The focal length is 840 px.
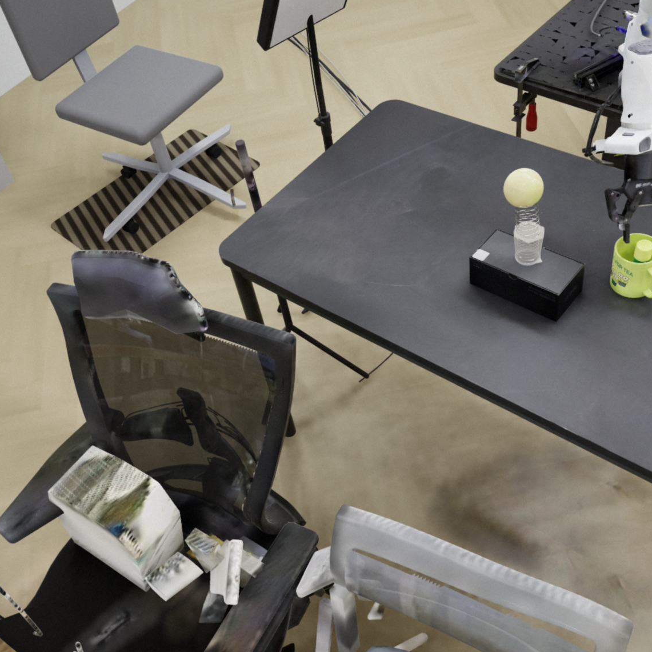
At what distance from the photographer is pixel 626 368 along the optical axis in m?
1.550

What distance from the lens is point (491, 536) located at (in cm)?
215.8

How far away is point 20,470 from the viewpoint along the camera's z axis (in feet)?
8.256

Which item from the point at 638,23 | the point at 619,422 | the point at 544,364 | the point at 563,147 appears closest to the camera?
the point at 619,422

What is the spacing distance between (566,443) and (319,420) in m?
0.699

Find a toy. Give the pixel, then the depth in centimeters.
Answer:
(528, 185), 154.9 centimeters

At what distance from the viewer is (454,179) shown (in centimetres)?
197.9

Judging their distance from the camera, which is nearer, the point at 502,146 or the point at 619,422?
the point at 619,422

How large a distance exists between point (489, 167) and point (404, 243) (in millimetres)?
313

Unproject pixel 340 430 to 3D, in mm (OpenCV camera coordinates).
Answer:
(43, 303, 2448)

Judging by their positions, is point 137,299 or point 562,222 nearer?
point 137,299

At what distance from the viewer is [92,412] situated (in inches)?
66.28

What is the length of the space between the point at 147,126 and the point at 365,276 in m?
1.309

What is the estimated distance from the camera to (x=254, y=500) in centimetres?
161.4

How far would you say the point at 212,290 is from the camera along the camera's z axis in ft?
9.578

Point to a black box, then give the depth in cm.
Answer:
[554,280], 161.8 cm

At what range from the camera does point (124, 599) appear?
169.9cm

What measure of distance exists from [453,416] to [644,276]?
3.007 ft

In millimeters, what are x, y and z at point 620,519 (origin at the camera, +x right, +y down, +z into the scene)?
(747, 492, 2139)
